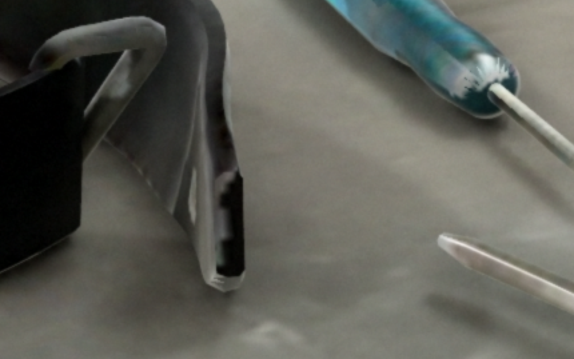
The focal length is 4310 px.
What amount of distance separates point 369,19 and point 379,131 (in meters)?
0.018

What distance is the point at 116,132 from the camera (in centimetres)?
44.0

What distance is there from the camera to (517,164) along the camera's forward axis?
437 millimetres

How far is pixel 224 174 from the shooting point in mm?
397

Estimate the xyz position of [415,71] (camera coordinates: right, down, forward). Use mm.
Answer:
(13, -11, 451)

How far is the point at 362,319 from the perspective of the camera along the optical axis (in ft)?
1.332

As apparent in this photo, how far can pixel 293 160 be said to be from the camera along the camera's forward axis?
17.30 inches

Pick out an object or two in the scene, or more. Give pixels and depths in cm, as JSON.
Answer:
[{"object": "blue mini screwdriver", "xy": [386, 22], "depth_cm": 45.6}]

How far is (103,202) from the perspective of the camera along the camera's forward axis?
0.432 m

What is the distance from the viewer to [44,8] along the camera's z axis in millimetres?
450

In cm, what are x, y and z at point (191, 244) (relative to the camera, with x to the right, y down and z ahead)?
(-0.9, 0.6, 42.2)

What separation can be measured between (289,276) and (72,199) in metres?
0.023

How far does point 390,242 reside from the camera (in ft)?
1.382
